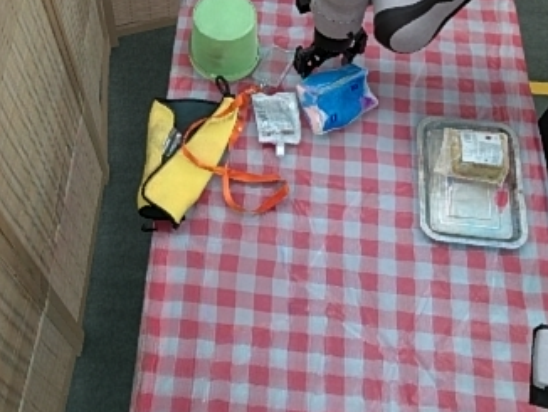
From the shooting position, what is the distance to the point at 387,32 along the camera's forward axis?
1.136 meters

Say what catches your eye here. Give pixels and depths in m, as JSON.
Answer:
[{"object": "blue plastic package", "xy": [323, 105], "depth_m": 1.353}, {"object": "metal tray", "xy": [446, 217], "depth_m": 1.339}]

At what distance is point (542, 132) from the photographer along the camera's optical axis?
1.713 metres

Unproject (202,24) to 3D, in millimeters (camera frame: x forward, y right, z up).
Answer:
(1332, -134, 341)

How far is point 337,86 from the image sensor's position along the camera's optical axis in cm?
134.2

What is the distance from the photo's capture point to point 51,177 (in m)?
1.519

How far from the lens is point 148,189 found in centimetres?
127.3

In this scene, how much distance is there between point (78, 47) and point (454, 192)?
972mm

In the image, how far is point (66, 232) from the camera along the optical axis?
1.683m

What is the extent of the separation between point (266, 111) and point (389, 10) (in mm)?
341

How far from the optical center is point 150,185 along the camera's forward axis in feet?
4.189

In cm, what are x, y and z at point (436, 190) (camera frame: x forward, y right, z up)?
(136.0, 29.4, 3.0)

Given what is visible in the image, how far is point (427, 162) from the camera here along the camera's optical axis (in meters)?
1.384
